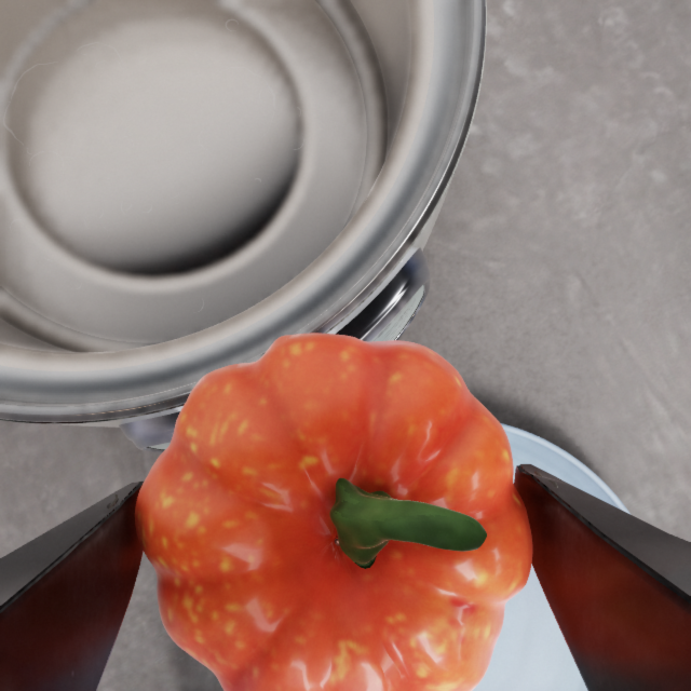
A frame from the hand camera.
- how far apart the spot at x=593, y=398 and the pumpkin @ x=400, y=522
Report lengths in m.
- 0.244 metres
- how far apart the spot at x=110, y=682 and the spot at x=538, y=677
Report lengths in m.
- 0.200 metres
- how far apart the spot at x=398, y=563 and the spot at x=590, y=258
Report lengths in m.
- 0.248 metres
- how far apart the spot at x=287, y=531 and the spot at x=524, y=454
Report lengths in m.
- 0.206 metres
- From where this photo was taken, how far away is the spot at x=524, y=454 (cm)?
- 28.9 centimetres
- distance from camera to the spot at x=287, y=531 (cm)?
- 10.7 centimetres
